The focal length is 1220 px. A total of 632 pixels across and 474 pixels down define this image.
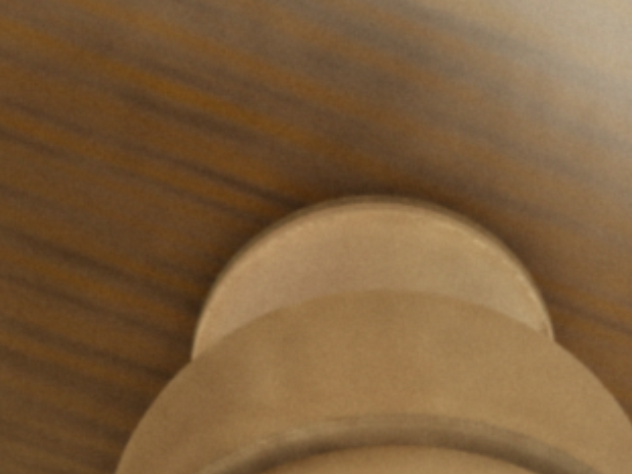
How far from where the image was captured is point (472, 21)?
127 mm

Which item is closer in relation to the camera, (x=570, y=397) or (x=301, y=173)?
(x=570, y=397)

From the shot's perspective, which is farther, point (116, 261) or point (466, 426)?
point (116, 261)

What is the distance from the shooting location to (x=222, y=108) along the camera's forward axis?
13.1 centimetres

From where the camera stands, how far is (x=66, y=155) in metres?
0.13

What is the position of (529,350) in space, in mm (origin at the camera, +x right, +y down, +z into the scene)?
(17, 9, 94)

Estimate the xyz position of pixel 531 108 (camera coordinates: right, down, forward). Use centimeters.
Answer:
(2.3, -1.4, 13.0)

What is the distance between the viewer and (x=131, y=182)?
0.13 meters

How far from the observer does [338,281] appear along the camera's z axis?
0.423 feet

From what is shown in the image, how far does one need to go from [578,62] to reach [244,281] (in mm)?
43

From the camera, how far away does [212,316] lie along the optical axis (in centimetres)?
13.5

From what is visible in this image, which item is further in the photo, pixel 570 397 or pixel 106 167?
pixel 106 167

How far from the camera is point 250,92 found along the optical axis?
0.428 feet

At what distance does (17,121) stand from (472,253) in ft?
0.17

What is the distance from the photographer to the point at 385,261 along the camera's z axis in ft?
0.42

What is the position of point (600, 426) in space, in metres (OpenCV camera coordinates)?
(0.021, 0.014, 0.091)

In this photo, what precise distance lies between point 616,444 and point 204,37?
0.207ft

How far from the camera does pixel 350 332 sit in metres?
0.09
